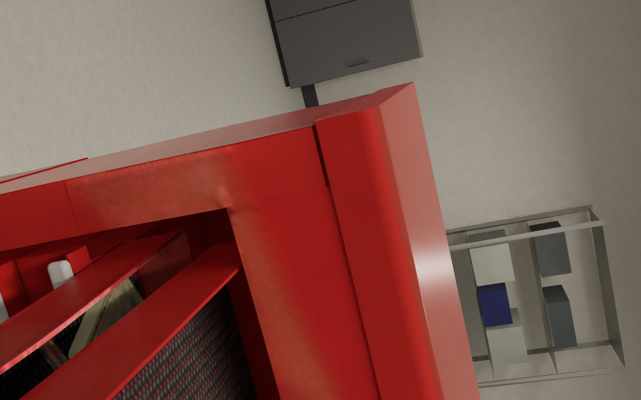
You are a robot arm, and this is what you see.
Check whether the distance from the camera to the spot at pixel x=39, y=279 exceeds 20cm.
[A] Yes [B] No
[A] Yes
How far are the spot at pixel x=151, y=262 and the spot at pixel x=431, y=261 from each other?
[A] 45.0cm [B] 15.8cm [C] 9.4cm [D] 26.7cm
[B] 15.8cm
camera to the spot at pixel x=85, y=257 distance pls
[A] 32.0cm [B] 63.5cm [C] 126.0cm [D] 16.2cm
[A] 32.0cm
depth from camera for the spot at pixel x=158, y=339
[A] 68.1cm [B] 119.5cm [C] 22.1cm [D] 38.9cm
[C] 22.1cm
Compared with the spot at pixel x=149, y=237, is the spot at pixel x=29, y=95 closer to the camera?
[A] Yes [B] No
[B] No
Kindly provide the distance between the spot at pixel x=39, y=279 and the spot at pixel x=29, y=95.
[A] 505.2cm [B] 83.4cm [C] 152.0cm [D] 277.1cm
[C] 152.0cm
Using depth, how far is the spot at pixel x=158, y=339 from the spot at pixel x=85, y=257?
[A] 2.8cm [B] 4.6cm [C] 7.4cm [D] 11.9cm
[D] 11.9cm
